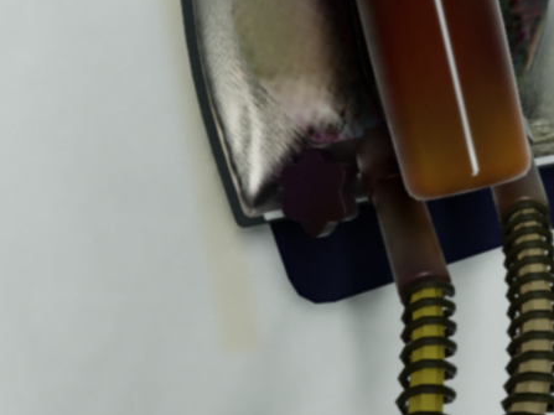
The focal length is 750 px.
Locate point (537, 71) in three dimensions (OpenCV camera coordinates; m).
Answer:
(0.075, -0.039, 0.214)

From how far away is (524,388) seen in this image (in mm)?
163

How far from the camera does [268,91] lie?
0.712ft

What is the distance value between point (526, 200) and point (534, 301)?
0.101ft

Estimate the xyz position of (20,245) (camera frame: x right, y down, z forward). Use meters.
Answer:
(-0.096, 0.014, 0.286)

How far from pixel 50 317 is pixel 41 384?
0.026m

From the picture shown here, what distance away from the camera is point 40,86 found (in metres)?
0.283

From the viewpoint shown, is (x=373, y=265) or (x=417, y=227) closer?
(x=417, y=227)

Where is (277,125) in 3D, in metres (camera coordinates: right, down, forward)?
(0.000, -0.024, 0.224)

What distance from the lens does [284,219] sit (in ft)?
0.861

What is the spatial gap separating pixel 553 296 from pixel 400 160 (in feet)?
0.160

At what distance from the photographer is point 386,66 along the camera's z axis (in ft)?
0.537

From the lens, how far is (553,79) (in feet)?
0.739

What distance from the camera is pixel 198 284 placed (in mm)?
281

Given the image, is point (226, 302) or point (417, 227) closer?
point (417, 227)

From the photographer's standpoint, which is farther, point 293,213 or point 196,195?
point 196,195

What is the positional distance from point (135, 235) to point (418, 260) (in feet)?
0.439

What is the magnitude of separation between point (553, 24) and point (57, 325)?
7.94 inches

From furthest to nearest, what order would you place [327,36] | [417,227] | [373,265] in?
[373,265] > [327,36] > [417,227]

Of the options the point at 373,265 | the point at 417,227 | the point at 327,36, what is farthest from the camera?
the point at 373,265

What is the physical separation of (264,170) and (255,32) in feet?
0.150

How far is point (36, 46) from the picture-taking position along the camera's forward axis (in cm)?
28.3

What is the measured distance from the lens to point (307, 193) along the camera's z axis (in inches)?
8.65
